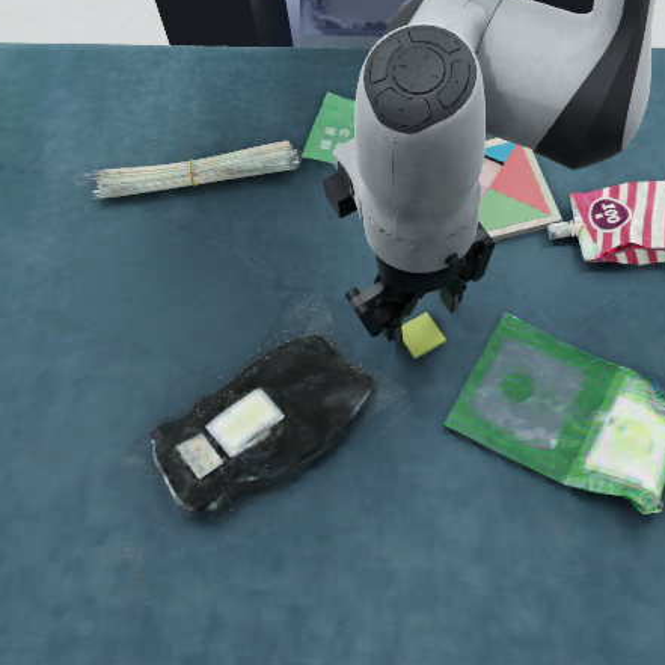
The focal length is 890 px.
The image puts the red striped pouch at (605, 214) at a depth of 871 mm.
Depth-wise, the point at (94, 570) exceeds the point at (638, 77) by 219 mm.
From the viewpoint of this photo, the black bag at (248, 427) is 800 mm away.
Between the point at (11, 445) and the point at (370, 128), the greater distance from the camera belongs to the point at (11, 445).
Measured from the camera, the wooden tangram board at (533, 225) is 893 mm away.
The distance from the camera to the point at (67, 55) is 1059 mm.
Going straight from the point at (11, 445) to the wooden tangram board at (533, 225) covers 547 mm.
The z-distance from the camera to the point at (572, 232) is 881 mm.
